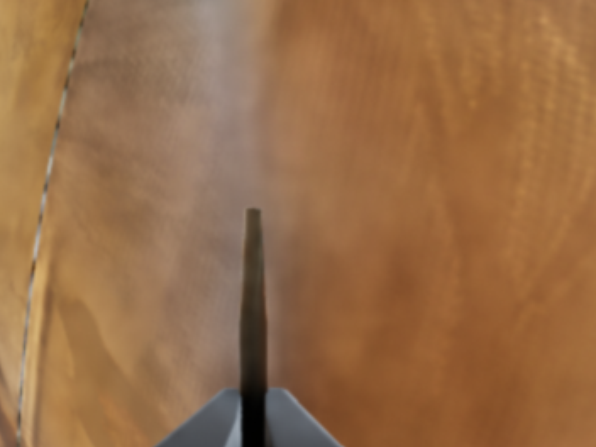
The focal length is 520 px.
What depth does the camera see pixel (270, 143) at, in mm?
~100 millimeters
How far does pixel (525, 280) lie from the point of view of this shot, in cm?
~7.8 centimeters
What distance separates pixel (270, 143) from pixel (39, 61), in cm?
~9.0 centimeters
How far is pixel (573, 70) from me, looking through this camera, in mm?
~72 millimeters
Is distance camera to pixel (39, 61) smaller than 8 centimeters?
no
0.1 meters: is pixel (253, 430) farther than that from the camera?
no
